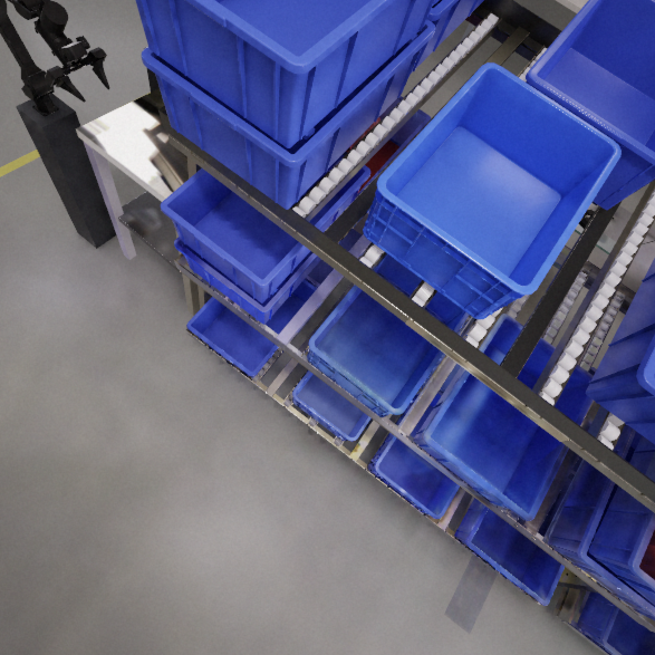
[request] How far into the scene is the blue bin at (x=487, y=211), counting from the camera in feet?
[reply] 3 feet
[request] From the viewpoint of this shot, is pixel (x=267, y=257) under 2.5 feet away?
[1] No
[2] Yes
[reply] [1]
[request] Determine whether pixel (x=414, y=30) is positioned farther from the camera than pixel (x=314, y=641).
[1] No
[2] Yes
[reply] [1]
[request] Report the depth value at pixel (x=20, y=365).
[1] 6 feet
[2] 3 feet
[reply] [1]
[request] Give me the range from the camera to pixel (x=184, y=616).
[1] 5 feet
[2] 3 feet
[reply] [1]
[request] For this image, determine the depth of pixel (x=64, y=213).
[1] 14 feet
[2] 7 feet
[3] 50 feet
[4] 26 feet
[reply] [2]
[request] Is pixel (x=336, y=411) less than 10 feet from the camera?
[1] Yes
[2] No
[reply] [1]
